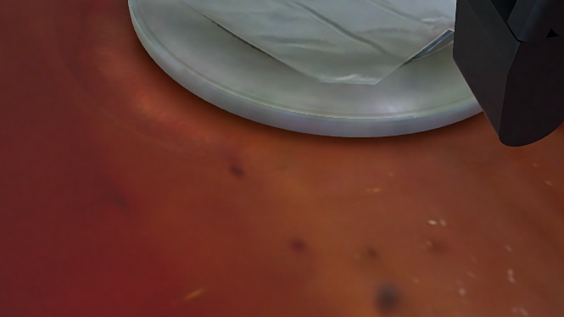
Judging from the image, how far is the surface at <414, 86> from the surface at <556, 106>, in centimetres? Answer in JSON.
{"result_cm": 17.1}
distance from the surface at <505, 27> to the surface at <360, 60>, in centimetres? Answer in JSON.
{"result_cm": 21.5}
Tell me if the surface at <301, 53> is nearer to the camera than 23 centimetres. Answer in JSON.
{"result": false}
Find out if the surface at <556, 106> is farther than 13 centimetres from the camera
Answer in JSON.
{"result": true}
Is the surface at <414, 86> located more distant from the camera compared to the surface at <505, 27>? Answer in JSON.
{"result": true}
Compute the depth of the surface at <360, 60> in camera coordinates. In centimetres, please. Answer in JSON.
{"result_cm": 50.7}
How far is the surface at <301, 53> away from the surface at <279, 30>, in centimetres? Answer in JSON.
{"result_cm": 2.4}
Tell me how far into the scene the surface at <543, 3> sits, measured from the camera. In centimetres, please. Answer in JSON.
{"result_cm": 27.5}
